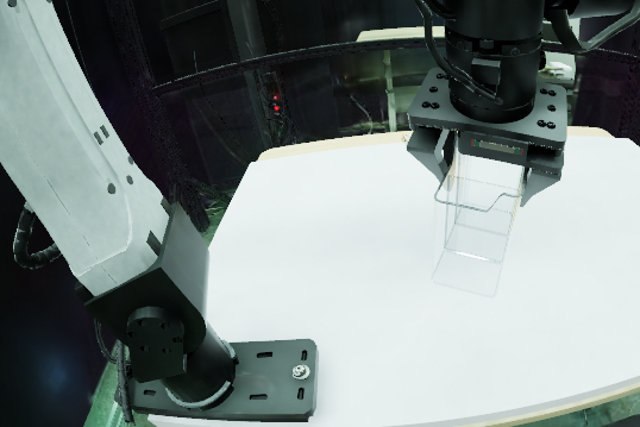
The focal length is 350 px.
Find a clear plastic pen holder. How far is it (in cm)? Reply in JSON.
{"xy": [465, 198], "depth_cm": 27.3}
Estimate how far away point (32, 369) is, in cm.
70.8
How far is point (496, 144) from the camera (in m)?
0.197
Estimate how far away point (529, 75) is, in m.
0.163
